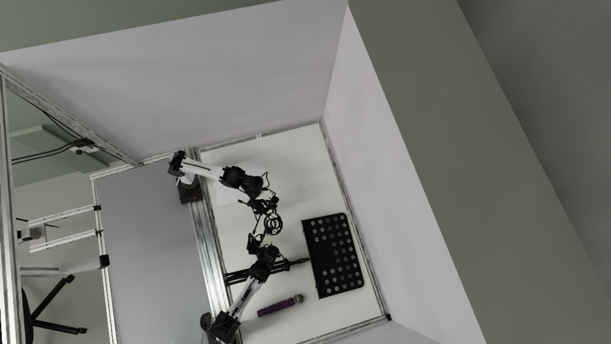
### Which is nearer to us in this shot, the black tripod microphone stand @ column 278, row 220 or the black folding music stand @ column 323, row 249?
the black tripod microphone stand

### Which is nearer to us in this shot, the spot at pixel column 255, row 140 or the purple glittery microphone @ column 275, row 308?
the purple glittery microphone @ column 275, row 308

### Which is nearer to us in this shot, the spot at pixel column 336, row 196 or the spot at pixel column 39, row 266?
the spot at pixel column 39, row 266

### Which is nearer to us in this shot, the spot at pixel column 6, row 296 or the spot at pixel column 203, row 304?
the spot at pixel column 6, row 296

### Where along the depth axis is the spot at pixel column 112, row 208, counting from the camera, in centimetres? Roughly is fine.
182 cm

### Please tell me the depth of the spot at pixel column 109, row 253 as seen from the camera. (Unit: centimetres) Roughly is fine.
175 cm

